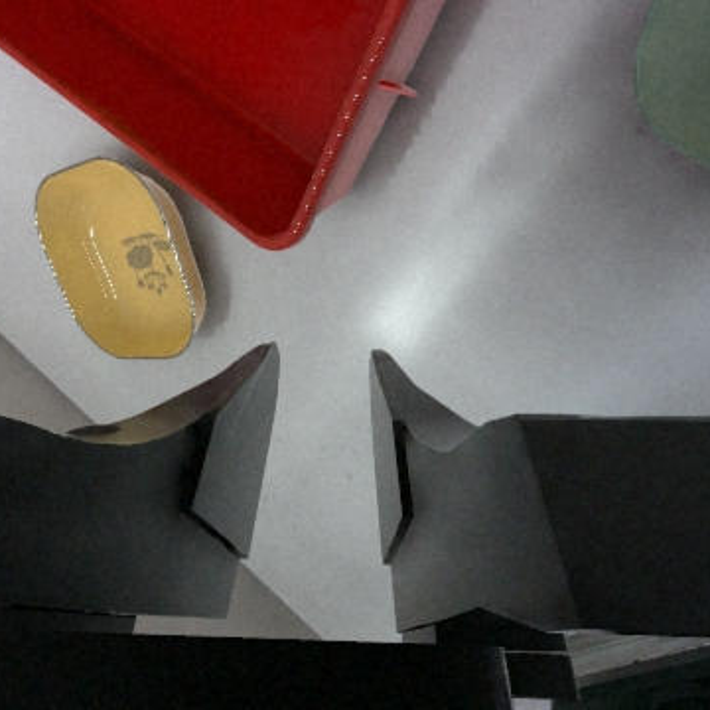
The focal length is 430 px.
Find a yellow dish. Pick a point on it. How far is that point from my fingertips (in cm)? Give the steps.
Where the fingertips would meet: at (320, 345), depth ≈ 13.5 cm
Yellow dish: at (119, 241), depth ≈ 34.8 cm
Ahead = object depth − fingertip depth = 34.8 − 13.5 = 21.3 cm
Right of the fingertips ≈ -17.2 cm
Down from the fingertips ≈ -8.9 cm
Total distance = √(ahead² + right² + down²) = √(21.3² + (-17.2)² + (-8.9)²) = 28.8 cm
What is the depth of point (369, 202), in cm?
24.4
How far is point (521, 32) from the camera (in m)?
0.185
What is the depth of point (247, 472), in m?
0.110
